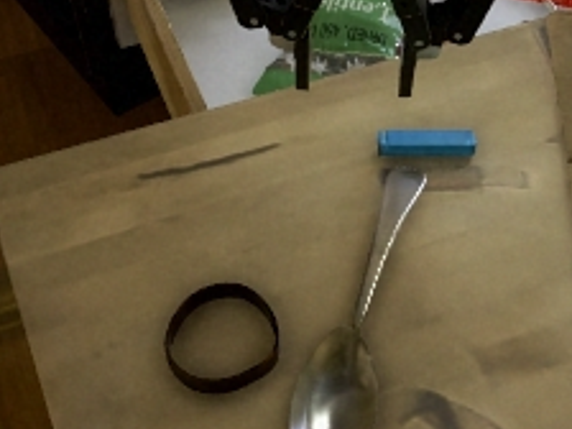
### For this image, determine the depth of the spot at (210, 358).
536 mm.

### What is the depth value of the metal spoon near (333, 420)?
509 mm.

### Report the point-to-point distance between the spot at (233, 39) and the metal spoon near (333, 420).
511 mm.

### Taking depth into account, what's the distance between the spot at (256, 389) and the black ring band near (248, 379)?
8 mm.

